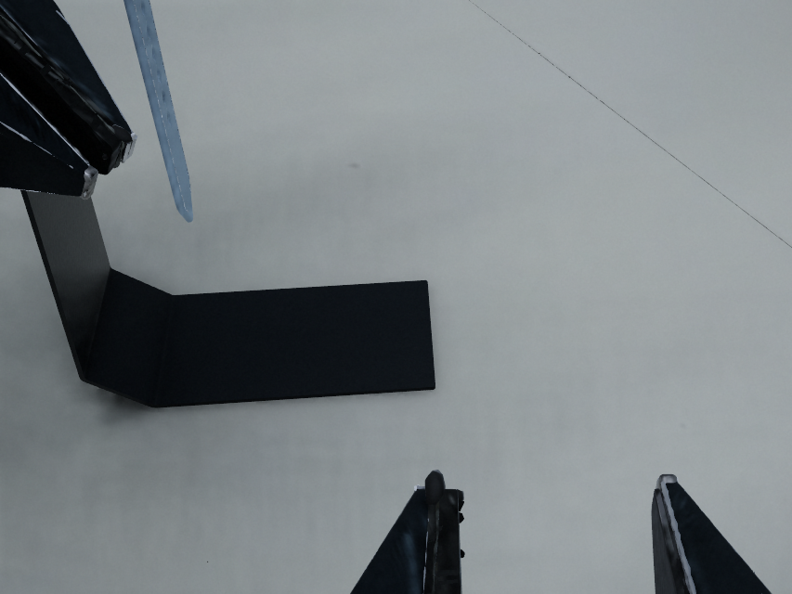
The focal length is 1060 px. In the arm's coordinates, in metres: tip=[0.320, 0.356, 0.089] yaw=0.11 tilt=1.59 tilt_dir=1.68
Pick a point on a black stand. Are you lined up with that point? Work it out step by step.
Black stand: at (214, 346)
Where the gripper would land, going straight down: below the image
Error right in the image ≈ -0.103 m
Error up in the image ≈ 0.186 m
Image right, in the arm's axes = (cos(yaw), sin(yaw)) = (cos(0.11), sin(0.11)) = (0.994, 0.110)
Image up, in the arm's axes = (-sin(yaw), cos(yaw)) = (-0.110, 0.994)
Move = error right × image right + error up × image up = -0.103 × (0.994, 0.110) + 0.186 × (-0.110, 0.994) = (-0.123, 0.174) m
New position = tip + move = (0.320, 0.356) + (-0.123, 0.174) = (0.197, 0.530) m
Length of the move = √((-0.123)² + 0.174²) = 0.213 m
Lined up (within 0.02 m)? 0.213 ≥ 0.02, so no
